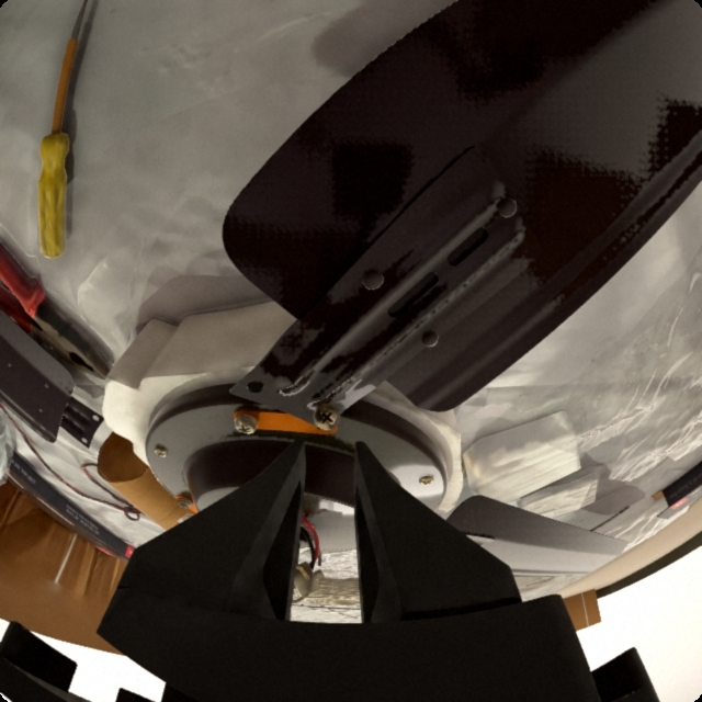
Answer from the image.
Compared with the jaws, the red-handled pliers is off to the left.
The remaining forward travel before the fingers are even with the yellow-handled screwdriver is 4.8 centimeters.
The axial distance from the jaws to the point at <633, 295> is 7.2 centimeters.
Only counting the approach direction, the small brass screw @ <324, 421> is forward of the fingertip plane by 0.9 centimeters.
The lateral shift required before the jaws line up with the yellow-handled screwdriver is 14.8 centimeters to the left.
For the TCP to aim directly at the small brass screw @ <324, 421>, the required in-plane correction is 0.2 centimeters to the left and 0.8 centimeters up.
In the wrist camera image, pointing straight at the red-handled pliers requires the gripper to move up.
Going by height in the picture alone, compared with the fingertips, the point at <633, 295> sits higher.
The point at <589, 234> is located 12.4 centimeters from the end effector's fingertips.
